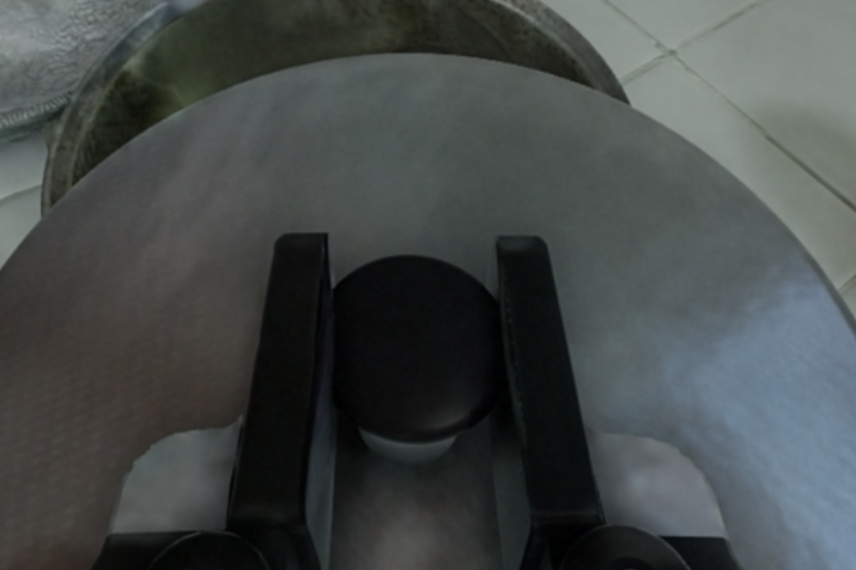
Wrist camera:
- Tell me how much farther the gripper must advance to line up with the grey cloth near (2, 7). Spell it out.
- One hundred ninety-nine millimetres
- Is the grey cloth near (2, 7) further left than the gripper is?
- Yes
